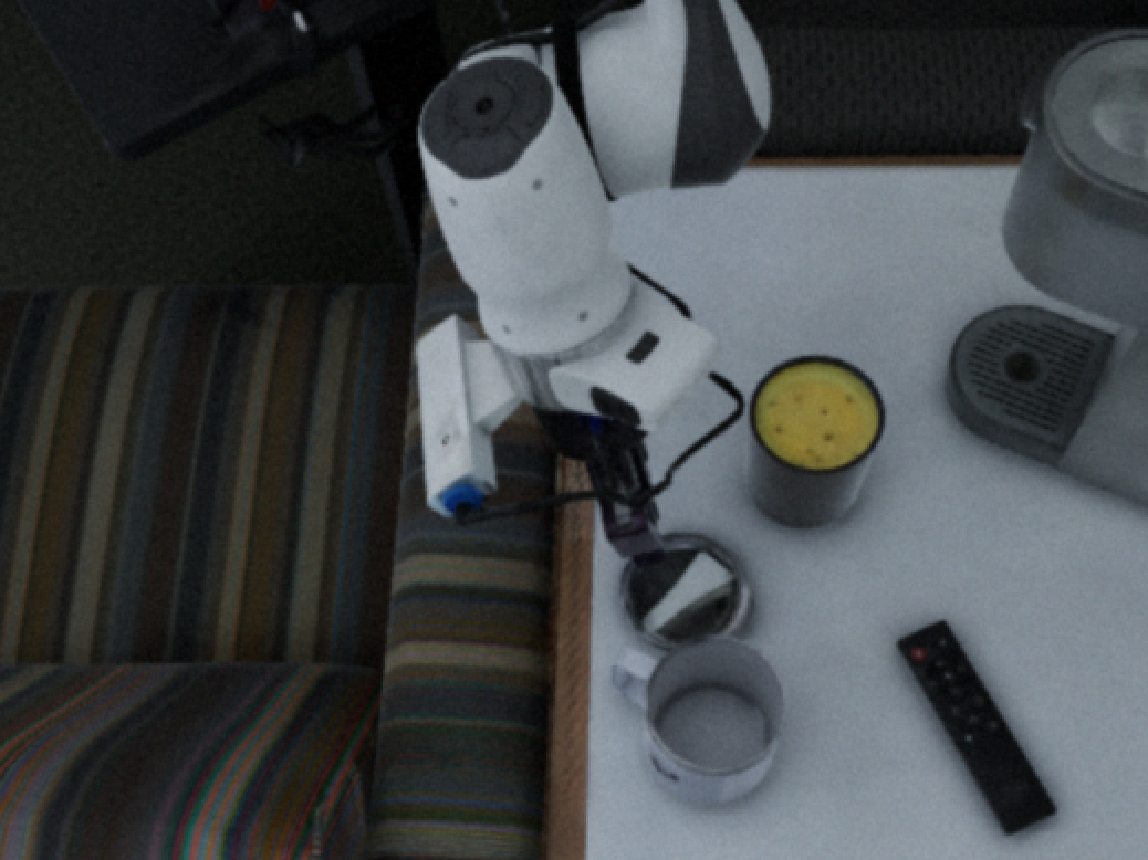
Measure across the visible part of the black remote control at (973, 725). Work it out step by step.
True size: about 15.1 cm
Endpoints: (919, 630), (1031, 824)
Apparent size = sqrt((1031 - 919)^2 + (824 - 630)^2) = 224 px
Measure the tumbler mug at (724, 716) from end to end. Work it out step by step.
True size: about 9.0 cm
Endpoints: (646, 729), (787, 707)
Apparent size = sqrt((787 - 646)^2 + (729 - 707)^2) = 143 px
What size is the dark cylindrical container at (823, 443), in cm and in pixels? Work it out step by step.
True size: about 12.5 cm
Endpoints: (807, 528), (821, 356)
Apparent size = sqrt((821 - 807)^2 + (528 - 356)^2) = 173 px
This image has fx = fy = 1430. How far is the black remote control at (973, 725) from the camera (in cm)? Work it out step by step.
Distance = focal length * true size / apparent size = 1430 * 15.1 / 224 = 96.4 cm
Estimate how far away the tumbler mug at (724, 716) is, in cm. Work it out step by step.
Distance = focal length * true size / apparent size = 1430 * 9.0 / 143 = 90.0 cm
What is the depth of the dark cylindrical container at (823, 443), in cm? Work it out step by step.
Distance = focal length * true size / apparent size = 1430 * 12.5 / 173 = 103.3 cm
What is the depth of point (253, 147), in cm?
200.7
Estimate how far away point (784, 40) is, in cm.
125.1
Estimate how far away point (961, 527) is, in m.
1.034
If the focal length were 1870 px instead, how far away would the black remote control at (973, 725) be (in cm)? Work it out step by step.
Distance = focal length * true size / apparent size = 1870 * 15.1 / 224 = 126.1 cm
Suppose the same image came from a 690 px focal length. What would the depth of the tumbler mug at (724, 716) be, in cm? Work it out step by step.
Distance = focal length * true size / apparent size = 690 * 9.0 / 143 = 43.4 cm
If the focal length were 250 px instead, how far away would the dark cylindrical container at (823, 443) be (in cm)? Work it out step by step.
Distance = focal length * true size / apparent size = 250 * 12.5 / 173 = 18.1 cm
